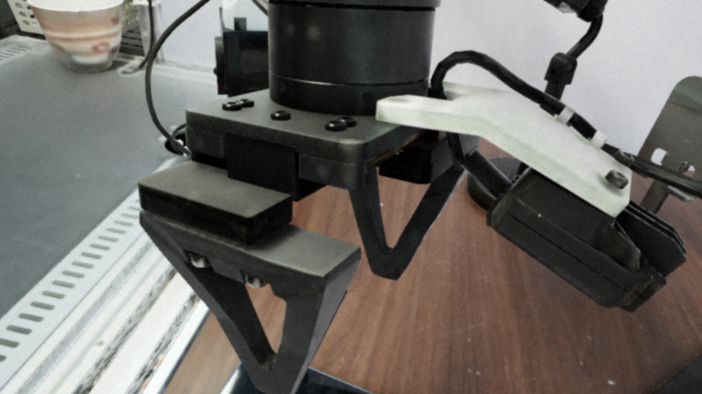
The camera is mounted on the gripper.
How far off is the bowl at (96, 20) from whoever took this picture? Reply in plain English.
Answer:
I'd say 641 millimeters.
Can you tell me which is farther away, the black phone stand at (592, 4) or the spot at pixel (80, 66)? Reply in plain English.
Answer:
The spot at pixel (80, 66).
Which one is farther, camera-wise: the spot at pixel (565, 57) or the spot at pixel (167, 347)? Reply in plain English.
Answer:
The spot at pixel (565, 57) is further away.
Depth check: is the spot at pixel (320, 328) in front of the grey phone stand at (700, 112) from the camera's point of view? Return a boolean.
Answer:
true
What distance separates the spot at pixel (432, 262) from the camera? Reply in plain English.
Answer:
Looks like 430 millimeters.
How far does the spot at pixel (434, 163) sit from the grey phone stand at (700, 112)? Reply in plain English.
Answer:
It's about 384 millimeters.
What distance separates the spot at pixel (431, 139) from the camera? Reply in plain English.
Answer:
The camera is 177 millimeters from the spot at pixel (431, 139).
